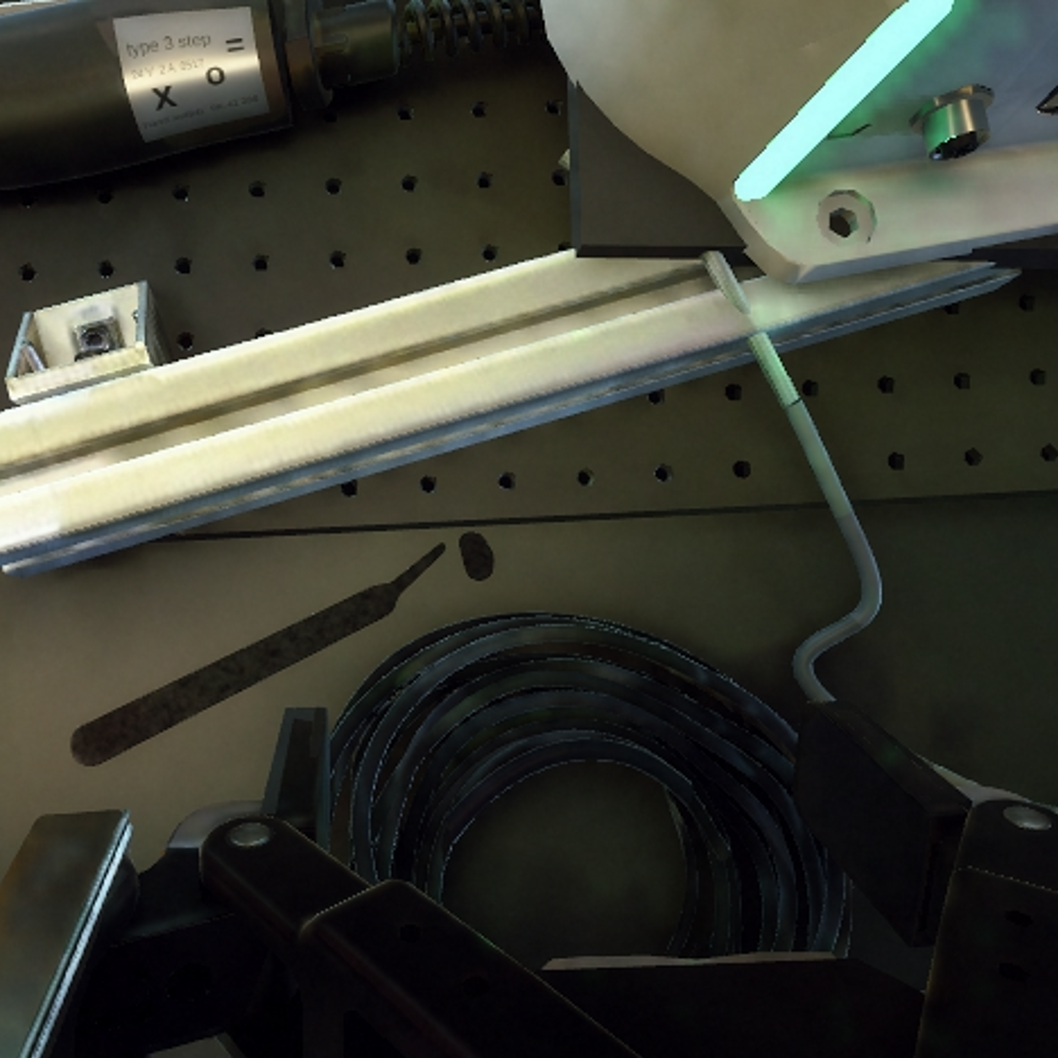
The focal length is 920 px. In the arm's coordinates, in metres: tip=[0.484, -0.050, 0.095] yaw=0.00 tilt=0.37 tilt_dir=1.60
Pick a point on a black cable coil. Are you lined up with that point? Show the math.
Black cable coil: pixel (627, 733)
Spot straight below the gripper: (489, 698)
Error right in the picture ≈ 0.043 m
Error up in the picture ≈ -0.012 m
Picture right, in the arm's axes = (cos(yaw), sin(yaw)) = (cos(0.00), sin(0.00)) = (1.000, 0.000)
Picture up, in the arm's axes = (-sin(yaw), cos(yaw)) = (0.000, 1.000)
Move = error right * picture right + error up * picture up = 0.043 * (1.000, 0.000) + (-0.012) * (0.000, 1.000) = (0.043, -0.012) m
New position = tip + move = (0.484, -0.050) + (0.043, -0.012) = (0.527, -0.062) m
Distance to move = sqrt(0.043^2 + (-0.012)^2) = 0.045 m
Lined up (within 0.02 m)? 0.045 >= 0.02, so no
